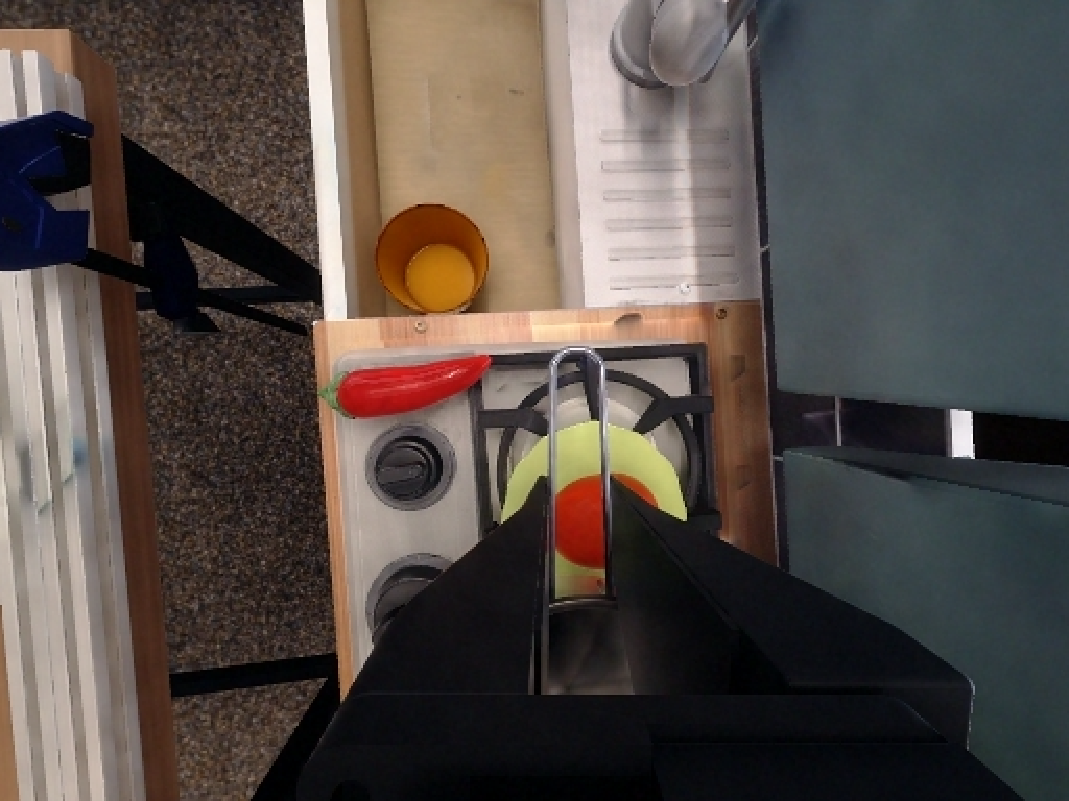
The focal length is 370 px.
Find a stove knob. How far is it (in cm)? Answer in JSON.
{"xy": [395, 468], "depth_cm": 18.4}
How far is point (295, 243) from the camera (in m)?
0.715
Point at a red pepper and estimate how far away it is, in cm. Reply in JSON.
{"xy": [345, 391], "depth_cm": 17.9}
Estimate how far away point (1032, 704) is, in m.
0.087
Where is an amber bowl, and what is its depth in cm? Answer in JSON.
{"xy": [420, 245], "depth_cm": 30.1}
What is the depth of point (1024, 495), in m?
0.087
